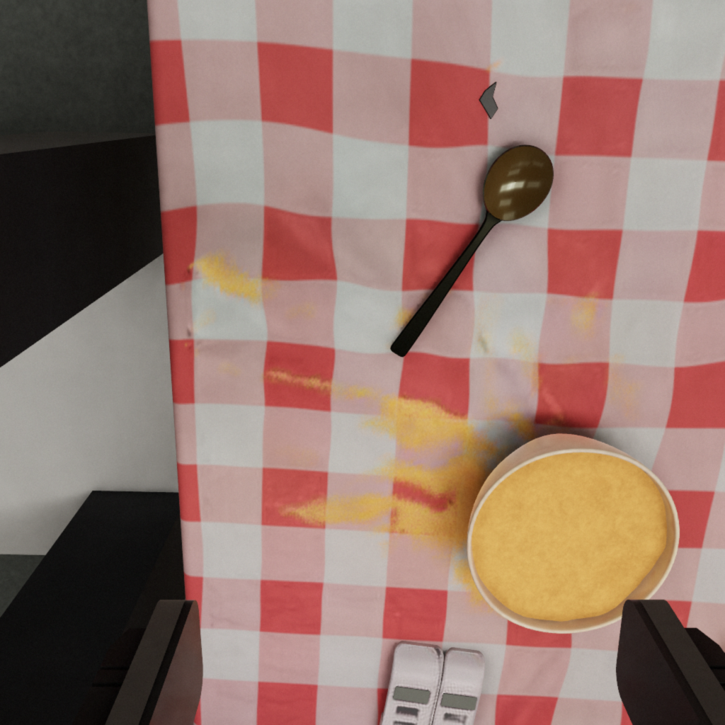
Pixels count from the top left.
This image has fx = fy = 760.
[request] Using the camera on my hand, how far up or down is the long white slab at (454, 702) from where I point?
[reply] It's 279 millimetres down.
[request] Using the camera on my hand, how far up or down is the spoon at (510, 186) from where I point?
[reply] It's 63 millimetres up.
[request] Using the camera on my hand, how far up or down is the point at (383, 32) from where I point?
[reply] It's 141 millimetres up.
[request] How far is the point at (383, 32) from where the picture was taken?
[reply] 399 millimetres.
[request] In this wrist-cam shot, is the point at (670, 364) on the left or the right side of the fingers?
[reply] I'm going with right.
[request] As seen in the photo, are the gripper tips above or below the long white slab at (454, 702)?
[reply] The gripper tips appear above the long white slab at (454, 702) in the photo.
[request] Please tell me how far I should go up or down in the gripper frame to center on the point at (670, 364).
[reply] Go 41 millimetres down.
